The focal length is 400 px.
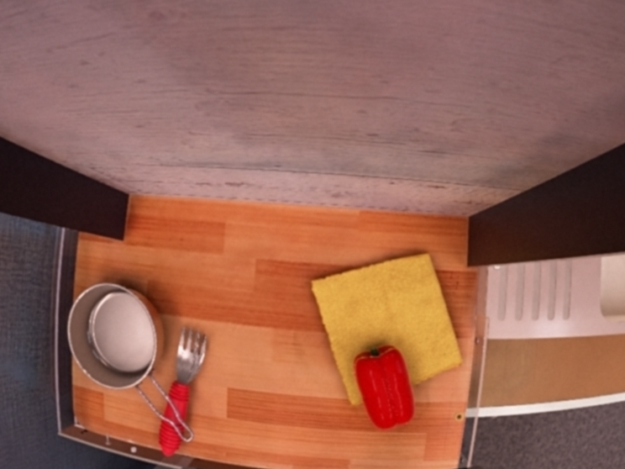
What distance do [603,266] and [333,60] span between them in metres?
0.46

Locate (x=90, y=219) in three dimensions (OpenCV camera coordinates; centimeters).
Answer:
(-19.3, -1.1, 31.4)

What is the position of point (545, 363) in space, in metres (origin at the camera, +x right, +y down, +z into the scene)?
(0.280, 0.159, 0.416)

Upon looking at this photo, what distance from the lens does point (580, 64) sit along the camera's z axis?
9.1cm

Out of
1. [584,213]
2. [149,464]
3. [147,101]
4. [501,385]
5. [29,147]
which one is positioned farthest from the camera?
[149,464]

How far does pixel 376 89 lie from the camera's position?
0.13 metres

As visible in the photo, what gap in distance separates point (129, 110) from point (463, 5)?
141mm

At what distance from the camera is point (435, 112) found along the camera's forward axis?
0.465ft

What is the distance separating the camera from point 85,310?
36.0 cm

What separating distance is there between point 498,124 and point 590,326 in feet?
0.98

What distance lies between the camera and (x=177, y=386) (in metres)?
0.34

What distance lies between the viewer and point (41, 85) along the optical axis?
0.13 m

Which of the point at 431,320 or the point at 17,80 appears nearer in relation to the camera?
the point at 17,80

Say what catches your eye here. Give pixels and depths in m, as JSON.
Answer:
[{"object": "red bell pepper", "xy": [394, 407], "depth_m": 0.303}, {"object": "silver metal pan", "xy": [112, 354], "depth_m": 0.366}, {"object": "red handled fork", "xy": [179, 395], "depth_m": 0.344}]

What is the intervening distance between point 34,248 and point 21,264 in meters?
0.02

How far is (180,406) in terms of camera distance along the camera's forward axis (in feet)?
1.13

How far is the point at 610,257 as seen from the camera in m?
0.40

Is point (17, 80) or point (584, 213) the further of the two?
point (584, 213)
